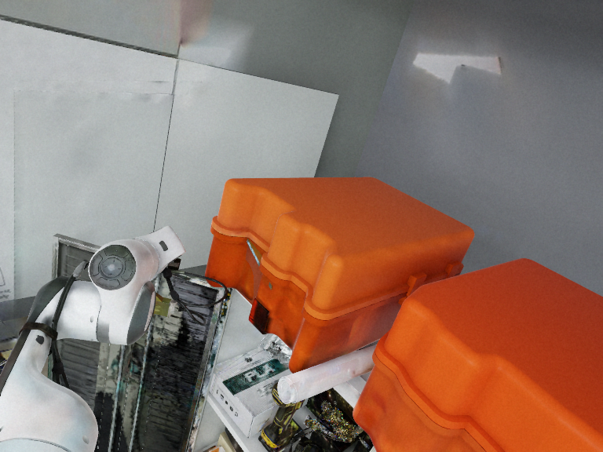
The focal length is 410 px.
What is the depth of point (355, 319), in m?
0.74
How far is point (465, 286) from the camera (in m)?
0.66
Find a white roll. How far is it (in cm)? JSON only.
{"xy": [344, 364], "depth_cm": 71.7}
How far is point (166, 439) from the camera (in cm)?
120.7
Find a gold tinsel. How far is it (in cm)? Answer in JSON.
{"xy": [323, 422], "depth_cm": 103.3}
